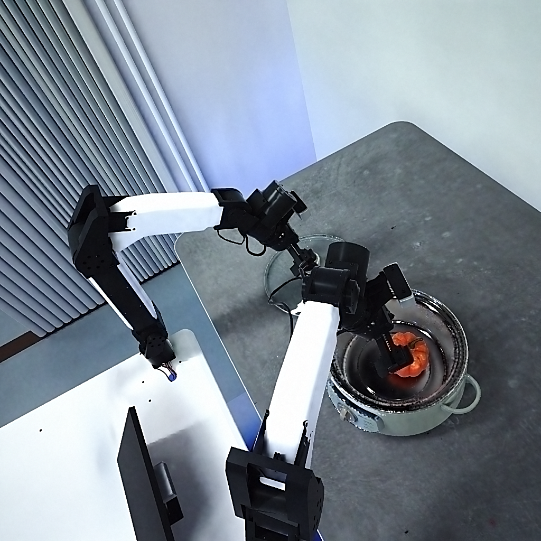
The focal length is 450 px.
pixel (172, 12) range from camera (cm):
147.9
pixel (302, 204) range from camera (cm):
87.4
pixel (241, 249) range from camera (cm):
115.9
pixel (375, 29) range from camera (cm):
122.9
